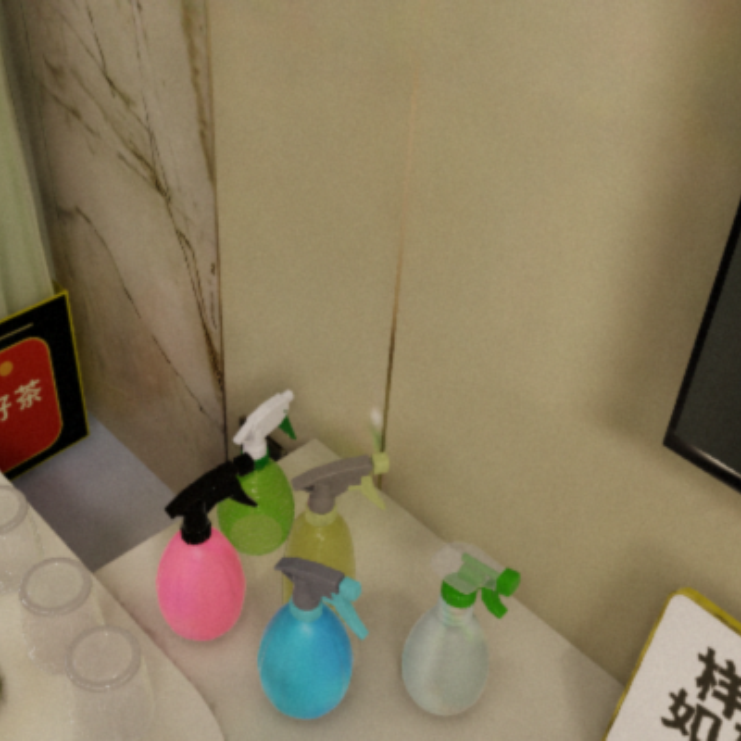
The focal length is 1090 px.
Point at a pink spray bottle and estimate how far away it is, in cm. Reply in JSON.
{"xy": [195, 606], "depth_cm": 108.7}
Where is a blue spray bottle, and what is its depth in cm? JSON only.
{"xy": [288, 653], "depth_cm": 101.0}
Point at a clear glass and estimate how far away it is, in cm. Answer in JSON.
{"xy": [8, 515], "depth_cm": 112.3}
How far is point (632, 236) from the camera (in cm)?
84.3
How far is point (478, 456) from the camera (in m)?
1.12
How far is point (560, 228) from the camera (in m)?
0.90
